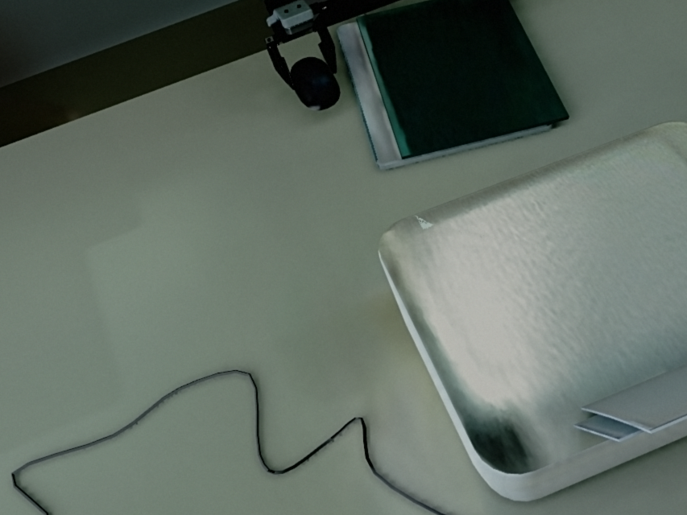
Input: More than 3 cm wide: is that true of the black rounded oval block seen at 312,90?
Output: Yes
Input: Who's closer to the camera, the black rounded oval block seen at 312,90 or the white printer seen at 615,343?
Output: The white printer is closest.
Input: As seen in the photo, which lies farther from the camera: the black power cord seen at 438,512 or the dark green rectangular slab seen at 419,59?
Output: The dark green rectangular slab, it's more distant.
